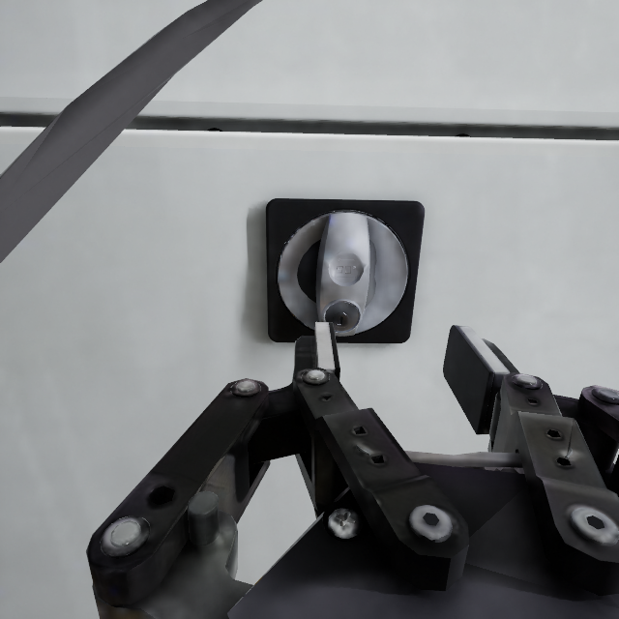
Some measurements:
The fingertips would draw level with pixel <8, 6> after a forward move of 118mm.
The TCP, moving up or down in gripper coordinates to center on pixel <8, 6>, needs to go 134mm up.
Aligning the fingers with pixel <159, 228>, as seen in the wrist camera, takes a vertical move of 25mm up.
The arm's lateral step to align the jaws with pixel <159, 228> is 112mm left.
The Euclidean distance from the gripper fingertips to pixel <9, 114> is 255mm.
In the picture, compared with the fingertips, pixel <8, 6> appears higher.
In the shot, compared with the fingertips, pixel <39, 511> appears lower.
